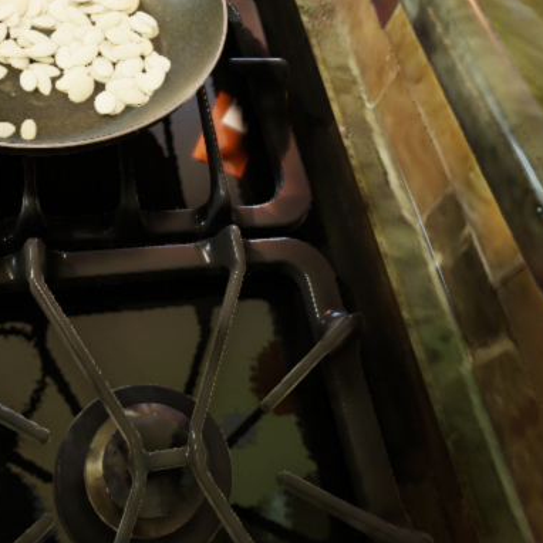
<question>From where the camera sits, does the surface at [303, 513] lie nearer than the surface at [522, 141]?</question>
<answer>Nope.</answer>
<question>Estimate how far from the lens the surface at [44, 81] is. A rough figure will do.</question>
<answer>It's 0.34 m away.</answer>
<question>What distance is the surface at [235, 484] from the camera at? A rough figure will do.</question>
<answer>Looks like 0.34 m.</answer>
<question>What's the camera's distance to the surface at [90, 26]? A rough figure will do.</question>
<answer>Close to 0.36 m.</answer>
